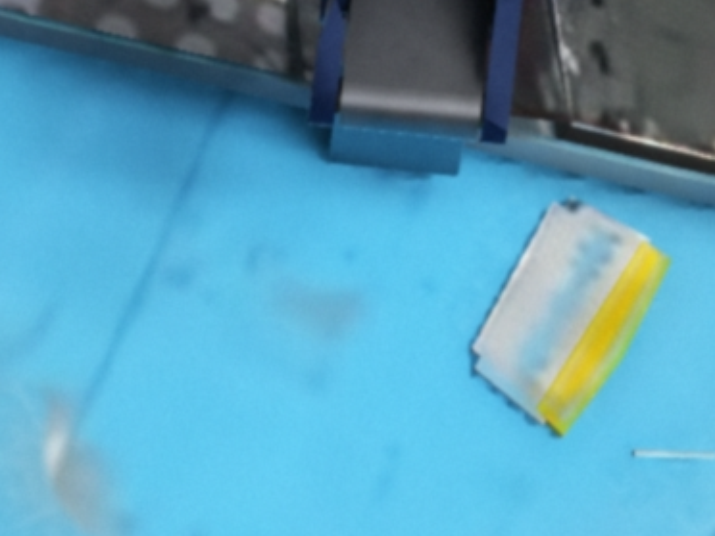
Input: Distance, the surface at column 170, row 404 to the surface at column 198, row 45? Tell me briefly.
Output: Around 6.9 cm, point to point.
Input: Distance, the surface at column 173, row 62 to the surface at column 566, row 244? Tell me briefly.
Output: Around 7.4 cm, point to point.
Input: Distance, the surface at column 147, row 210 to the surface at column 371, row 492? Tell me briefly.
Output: Around 6.1 cm, point to point.
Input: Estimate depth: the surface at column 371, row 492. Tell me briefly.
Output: Roughly 97.9 cm from the viewpoint.
